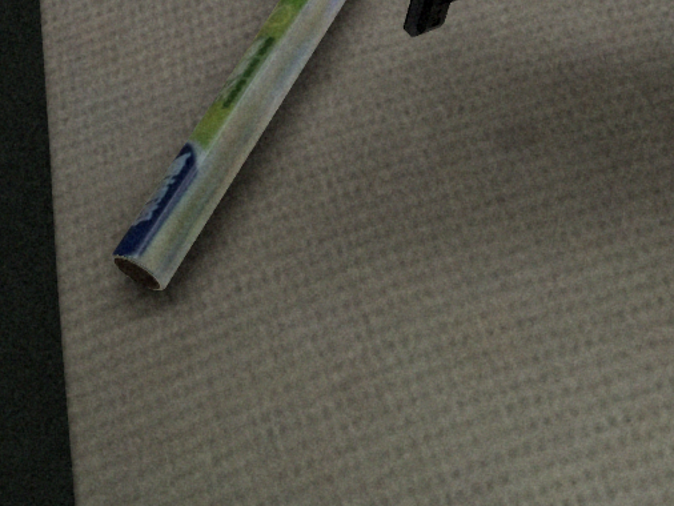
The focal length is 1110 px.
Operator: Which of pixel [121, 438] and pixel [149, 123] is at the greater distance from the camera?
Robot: Pixel [149, 123]
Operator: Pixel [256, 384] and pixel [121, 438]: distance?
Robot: 8 centimeters
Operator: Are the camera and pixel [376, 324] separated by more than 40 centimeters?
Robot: Yes
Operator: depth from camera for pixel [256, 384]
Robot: 65 centimeters
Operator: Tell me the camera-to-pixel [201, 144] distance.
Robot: 68 centimeters
